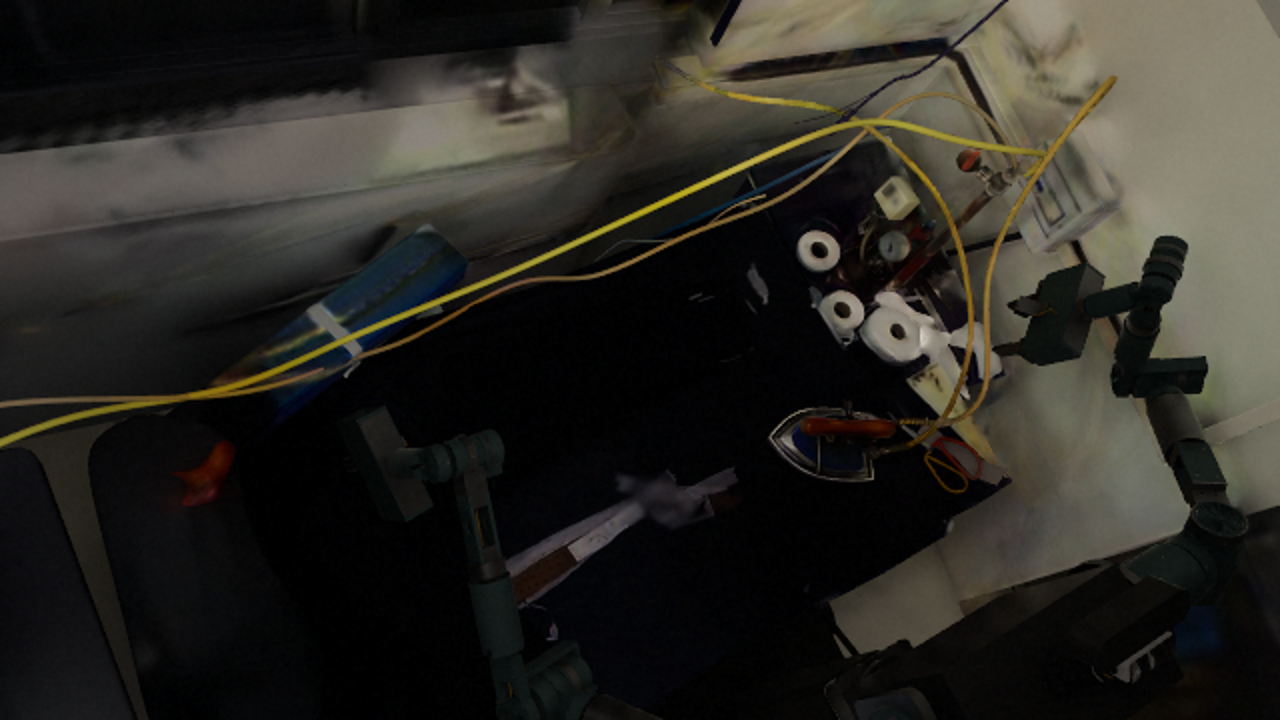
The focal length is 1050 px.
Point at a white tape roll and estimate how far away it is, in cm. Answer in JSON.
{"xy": [857, 315], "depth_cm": 211.3}
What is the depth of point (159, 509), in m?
1.446
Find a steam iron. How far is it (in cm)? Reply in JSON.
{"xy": [827, 441], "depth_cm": 192.4}
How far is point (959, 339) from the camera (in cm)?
219.1
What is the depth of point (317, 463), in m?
1.635
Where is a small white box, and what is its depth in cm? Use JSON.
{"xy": [905, 197], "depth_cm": 201.7}
